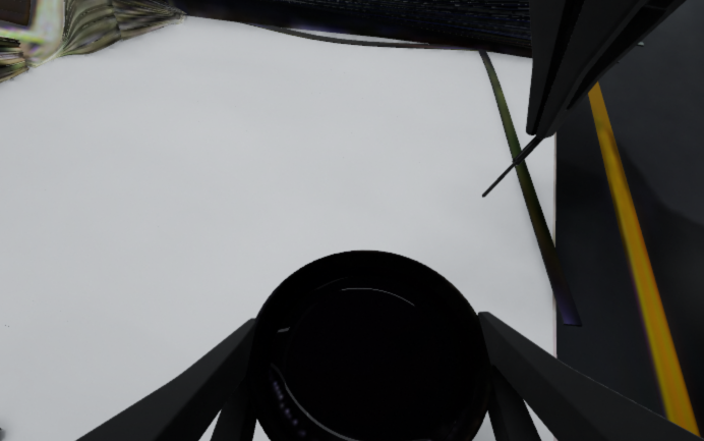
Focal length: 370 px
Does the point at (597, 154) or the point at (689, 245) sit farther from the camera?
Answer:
the point at (597, 154)
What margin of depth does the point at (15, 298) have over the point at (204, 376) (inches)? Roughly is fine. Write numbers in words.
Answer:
seven inches
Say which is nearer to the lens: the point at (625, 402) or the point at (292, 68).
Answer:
the point at (625, 402)
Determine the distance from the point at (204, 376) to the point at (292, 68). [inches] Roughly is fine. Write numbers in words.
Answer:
twenty inches
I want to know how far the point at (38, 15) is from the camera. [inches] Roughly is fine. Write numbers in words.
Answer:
twenty-three inches
